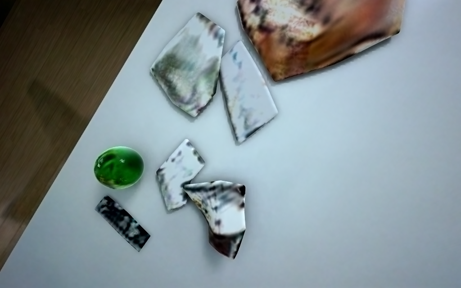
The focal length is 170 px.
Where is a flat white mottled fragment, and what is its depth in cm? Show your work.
Location: (178, 173)
Opposite edges: (163, 196), (200, 155)
Apparent size = √((200 − 163)² + (196 − 155)²) = 55 px
Physical size ≈ 8.9 cm
Distance = focal length × physical size ÷ apparent size = 170 × 8.9 ÷ 55 = 27.5 cm
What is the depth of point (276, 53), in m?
0.24
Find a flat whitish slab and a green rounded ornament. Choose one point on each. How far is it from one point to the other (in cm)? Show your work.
Flat whitish slab: pixel (258, 108), depth ≈ 24.8 cm
Green rounded ornament: pixel (124, 171), depth ≈ 23.3 cm
Offset in the image plane ≈ 20.9 cm
Depth offset = 24.8 − 23.3 = 1.5 cm
Distance = √(offset in the image plane² + depth offset²) = √(20.9² + 1.5²) = 21.0 cm
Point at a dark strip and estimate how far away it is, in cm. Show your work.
Location: (123, 224)
Opposite edges: (100, 200), (144, 244)
Apparent size = √((144 − 100)² + (244 − 200)²) = 62 px
Physical size ≈ 10.8 cm
Distance = focal length × physical size ÷ apparent size = 170 × 10.8 ÷ 62 = 29.6 cm
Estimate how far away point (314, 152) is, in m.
0.24
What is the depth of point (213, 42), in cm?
25.0
